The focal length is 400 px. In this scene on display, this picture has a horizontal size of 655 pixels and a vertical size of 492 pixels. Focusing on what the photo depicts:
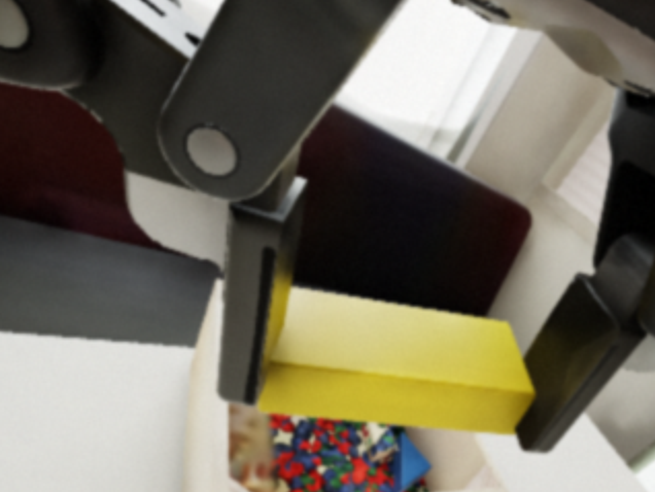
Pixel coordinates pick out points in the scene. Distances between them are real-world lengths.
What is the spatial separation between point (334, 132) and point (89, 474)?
708 millimetres

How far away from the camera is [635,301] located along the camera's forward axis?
0.183 ft

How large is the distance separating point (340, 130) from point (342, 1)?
0.799 meters

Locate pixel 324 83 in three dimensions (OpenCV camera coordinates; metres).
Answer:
(0.001, -0.016, 0.048)

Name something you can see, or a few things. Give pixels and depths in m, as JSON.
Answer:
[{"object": "yellow block", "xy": [433, 357], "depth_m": 0.084}, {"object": "blue triangle", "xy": [402, 462], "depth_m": 0.206}]

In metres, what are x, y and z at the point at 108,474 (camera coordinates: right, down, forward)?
(-0.088, 0.101, 0.187)

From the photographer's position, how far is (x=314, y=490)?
18.9cm

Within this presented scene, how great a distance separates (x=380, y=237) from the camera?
900 millimetres

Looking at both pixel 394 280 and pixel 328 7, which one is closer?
pixel 328 7

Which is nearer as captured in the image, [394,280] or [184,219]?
[184,219]

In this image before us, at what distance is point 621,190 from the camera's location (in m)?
0.065

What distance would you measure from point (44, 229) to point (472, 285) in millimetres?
823

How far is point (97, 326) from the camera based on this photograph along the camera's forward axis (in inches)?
24.30

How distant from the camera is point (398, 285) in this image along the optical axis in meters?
0.947

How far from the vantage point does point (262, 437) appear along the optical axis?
0.211 metres

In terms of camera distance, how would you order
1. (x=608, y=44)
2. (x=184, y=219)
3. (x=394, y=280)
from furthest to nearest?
1. (x=394, y=280)
2. (x=184, y=219)
3. (x=608, y=44)

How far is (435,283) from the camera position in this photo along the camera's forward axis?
0.970 m

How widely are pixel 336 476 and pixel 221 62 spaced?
0.680 ft
